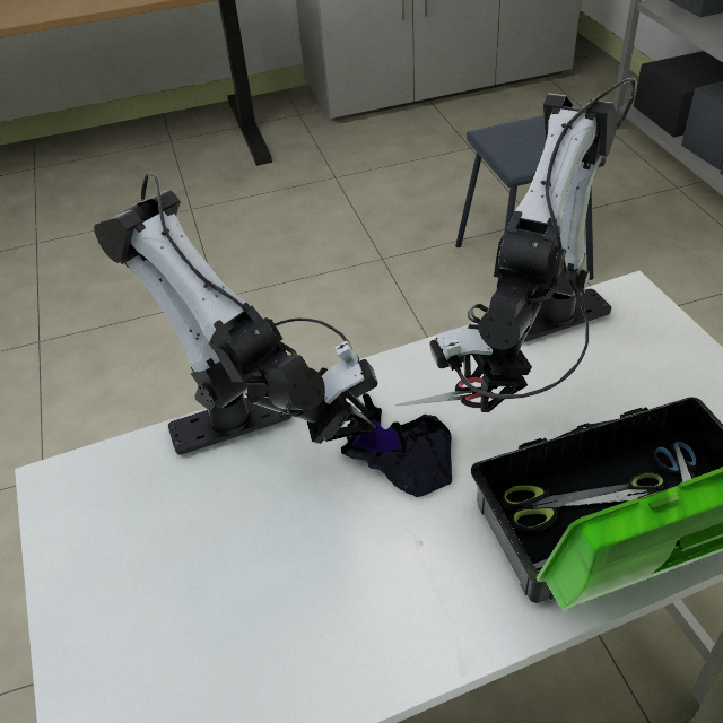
Where along the depth axis is pixel (395, 467), counting from the camera?
Somewhere near 121.8 cm.

Please tell me the depth of the toolbox near (646, 547) as seen from the camera.
About 84.5 cm from the camera.

distance camera the red handled scissors near (446, 397)
119.9 cm from the camera.

Distance of the blue handled scissors near (694, 465) from the lens?
The camera is 118.4 cm from the blue handled scissors near (694, 465).

